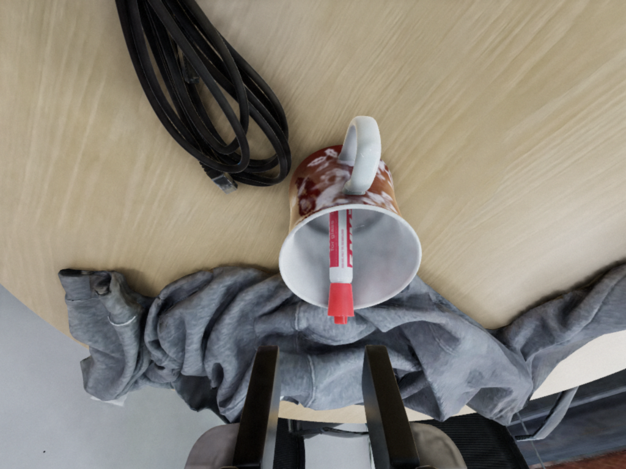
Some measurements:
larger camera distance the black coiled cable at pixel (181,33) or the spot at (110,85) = spot at (110,85)
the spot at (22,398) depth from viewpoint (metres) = 0.994
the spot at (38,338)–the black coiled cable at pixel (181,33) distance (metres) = 1.482
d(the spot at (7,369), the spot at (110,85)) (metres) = 1.364
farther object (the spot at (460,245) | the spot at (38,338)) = spot at (38,338)
